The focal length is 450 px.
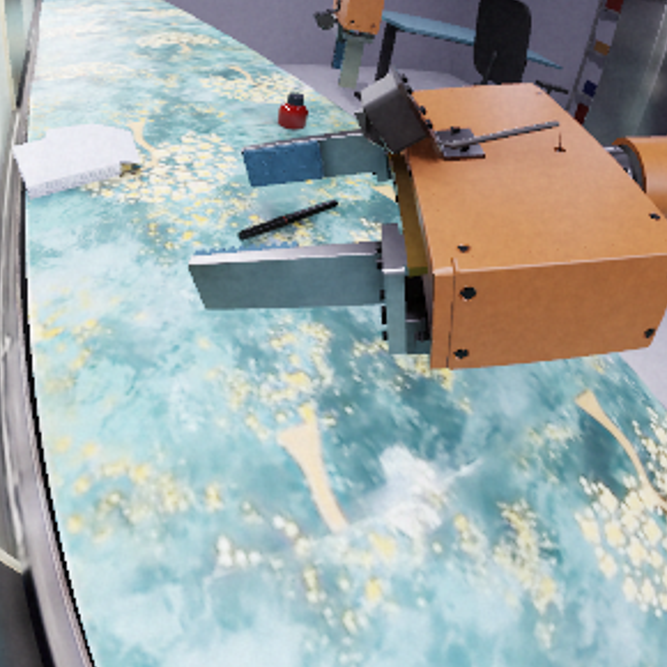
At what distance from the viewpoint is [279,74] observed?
0.832 m

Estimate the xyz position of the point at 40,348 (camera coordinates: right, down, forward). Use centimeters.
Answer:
(-21.8, 1.8, 29.2)

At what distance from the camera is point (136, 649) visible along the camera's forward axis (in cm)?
18.9

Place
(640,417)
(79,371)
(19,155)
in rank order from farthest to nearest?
(19,155)
(640,417)
(79,371)

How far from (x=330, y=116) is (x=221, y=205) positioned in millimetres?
353

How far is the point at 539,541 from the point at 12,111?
2.848 feet

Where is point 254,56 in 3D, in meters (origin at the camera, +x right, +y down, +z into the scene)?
(-0.165, -0.647, 0.913)

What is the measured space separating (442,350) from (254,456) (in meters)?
0.181

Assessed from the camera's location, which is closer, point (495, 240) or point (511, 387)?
point (495, 240)

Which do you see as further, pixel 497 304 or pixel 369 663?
pixel 369 663

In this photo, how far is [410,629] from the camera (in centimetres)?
23.3

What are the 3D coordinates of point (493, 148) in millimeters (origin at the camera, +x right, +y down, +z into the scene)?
(68, -72, 168)

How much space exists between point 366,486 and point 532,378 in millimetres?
196

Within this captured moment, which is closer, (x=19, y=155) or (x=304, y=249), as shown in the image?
(x=304, y=249)

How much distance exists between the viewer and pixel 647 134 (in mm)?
455

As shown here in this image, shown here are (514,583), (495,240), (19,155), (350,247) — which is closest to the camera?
(495,240)

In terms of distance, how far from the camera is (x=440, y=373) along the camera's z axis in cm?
37.3

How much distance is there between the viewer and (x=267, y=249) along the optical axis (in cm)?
15.8

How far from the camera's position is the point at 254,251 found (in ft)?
0.520

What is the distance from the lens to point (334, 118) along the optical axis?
2.307 ft

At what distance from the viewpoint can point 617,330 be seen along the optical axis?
0.137 meters

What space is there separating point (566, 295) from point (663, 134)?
54.4 cm

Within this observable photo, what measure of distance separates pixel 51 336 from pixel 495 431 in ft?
1.163
